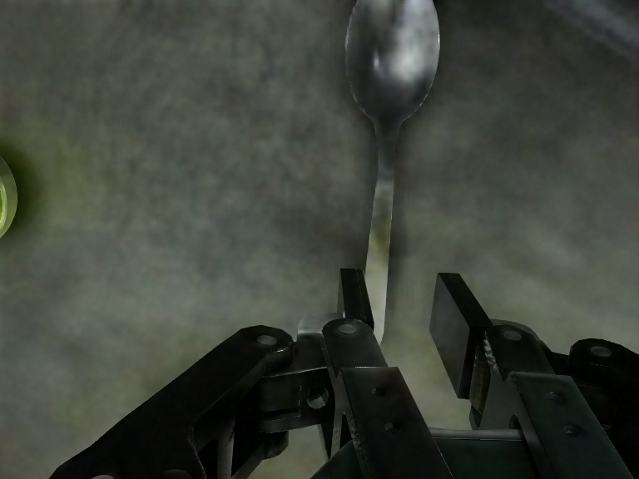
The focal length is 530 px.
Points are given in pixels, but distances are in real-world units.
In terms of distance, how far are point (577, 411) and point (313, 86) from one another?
13.3cm

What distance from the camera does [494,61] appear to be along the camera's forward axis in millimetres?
186

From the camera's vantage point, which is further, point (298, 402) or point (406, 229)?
point (406, 229)

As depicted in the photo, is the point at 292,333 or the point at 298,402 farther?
the point at 292,333

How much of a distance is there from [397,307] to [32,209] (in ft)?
0.449

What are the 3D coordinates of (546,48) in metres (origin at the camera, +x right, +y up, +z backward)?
(0.080, 0.067, -0.186)

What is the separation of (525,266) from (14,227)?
0.614 ft

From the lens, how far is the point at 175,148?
0.187 m

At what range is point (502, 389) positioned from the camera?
0.355ft

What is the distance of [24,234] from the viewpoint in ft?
0.622

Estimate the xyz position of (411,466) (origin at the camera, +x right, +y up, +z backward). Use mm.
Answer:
(14, -33, -78)

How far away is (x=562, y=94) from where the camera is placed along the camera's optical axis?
0.189 metres

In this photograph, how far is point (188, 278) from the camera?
0.194m

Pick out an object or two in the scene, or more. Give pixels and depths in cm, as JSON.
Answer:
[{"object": "teaspoon", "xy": [382, 31], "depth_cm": 18.0}]

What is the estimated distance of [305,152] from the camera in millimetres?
189

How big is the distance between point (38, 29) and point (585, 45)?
18.9 cm

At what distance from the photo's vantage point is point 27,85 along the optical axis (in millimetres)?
181
